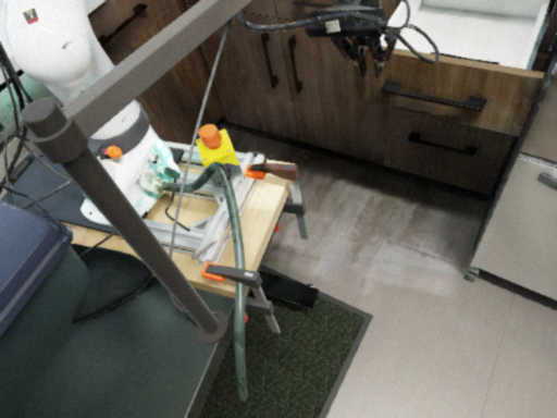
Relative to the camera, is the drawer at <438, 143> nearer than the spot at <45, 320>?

No.

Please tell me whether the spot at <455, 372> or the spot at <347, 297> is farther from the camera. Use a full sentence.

Depth comparison of the spot at <455, 372> and the spot at <347, 297>: the farther is the spot at <347, 297>.

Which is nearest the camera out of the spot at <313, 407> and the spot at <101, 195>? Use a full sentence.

In the depth comparison of the spot at <313, 407> and the spot at <101, 195>, the closer one is the spot at <101, 195>.

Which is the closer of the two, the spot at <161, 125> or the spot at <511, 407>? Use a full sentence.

When the spot at <161, 125> and the spot at <511, 407> are compared by distance to the camera, the closer is the spot at <511, 407>.

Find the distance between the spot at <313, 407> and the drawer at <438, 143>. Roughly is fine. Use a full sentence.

The distance from the spot at <313, 407> to the drawer at <438, 143> is 1.0 meters.

